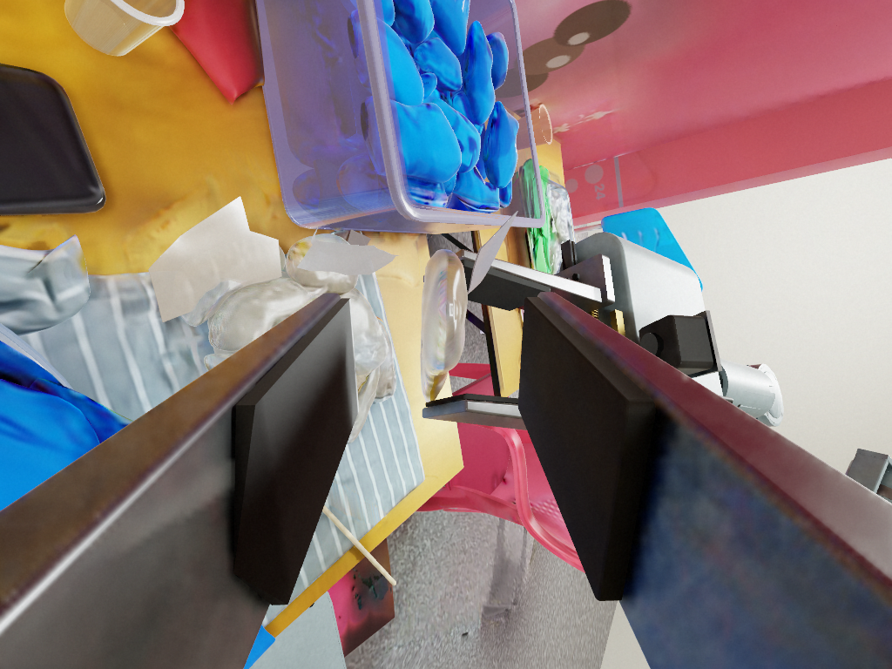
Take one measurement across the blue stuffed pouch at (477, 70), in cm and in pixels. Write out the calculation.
Real span ≈ 11.1 cm
Edges: (475, 21), (480, 125)
Span in the image = √((480 - 475)² + (125 - 21)²) = 104 px
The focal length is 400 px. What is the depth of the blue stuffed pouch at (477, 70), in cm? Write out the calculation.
Depth = focal length × real span / span in the image = 400 × 11.1 / 104 = 42.7 cm
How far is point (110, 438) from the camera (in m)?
0.034
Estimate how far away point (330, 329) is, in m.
0.072
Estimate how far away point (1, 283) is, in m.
0.201
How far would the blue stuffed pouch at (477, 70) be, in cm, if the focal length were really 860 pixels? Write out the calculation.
Depth = focal length × real span / span in the image = 860 × 11.1 / 104 = 91.8 cm
